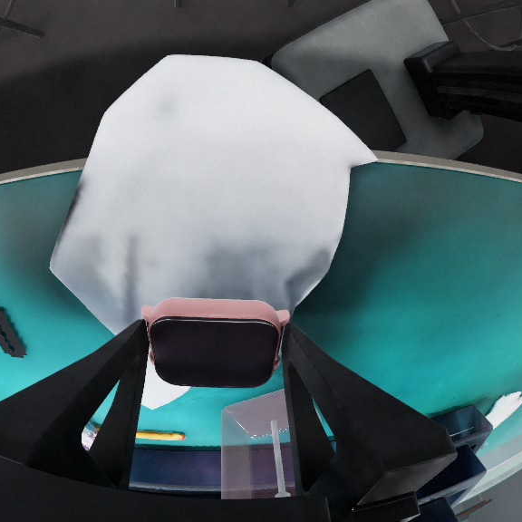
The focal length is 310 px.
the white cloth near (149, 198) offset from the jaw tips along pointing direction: 1.0 inches
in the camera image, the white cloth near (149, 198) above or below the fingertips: Above
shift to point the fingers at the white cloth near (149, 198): Left 1.0 inches, up 1.9 inches
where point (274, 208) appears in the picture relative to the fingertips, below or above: Above
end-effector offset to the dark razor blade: Left 5.1 inches, down 1.8 inches, forward 0.9 inches
